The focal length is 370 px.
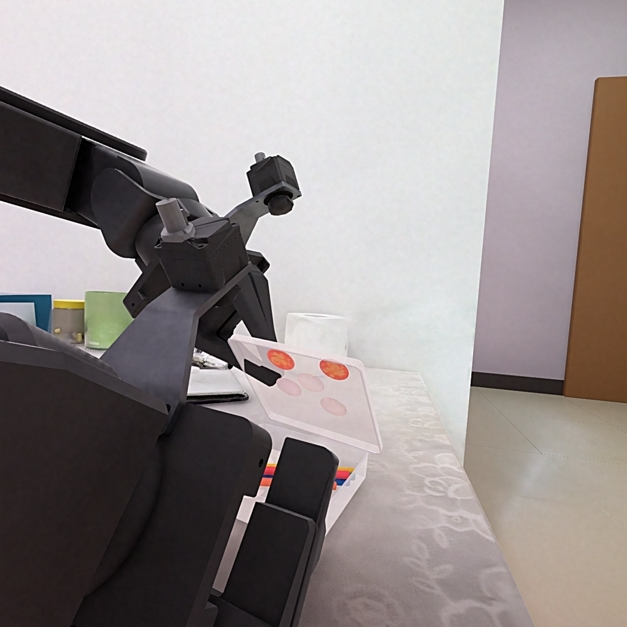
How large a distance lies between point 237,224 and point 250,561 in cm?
11.7

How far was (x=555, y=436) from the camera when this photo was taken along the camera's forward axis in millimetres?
1695

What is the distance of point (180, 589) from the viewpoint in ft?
0.292

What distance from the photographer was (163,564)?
0.306 feet

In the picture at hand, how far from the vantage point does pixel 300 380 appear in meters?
0.240

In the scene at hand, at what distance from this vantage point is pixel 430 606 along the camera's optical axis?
15.2 centimetres

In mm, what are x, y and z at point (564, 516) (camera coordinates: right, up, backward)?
(714, -578, -1051)

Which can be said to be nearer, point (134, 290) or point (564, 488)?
point (134, 290)

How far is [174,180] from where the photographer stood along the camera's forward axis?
11.92 inches

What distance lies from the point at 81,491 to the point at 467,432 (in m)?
1.835

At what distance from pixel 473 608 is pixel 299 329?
42.4cm

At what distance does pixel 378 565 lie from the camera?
0.570 feet

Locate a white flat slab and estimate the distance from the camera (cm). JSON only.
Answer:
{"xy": [222, 386], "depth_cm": 42.4}

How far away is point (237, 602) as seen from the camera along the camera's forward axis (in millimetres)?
103

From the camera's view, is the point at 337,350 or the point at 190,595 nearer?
the point at 190,595

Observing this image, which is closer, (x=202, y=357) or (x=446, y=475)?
(x=446, y=475)

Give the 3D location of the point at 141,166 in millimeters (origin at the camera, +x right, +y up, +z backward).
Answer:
(-130, 111, -278)
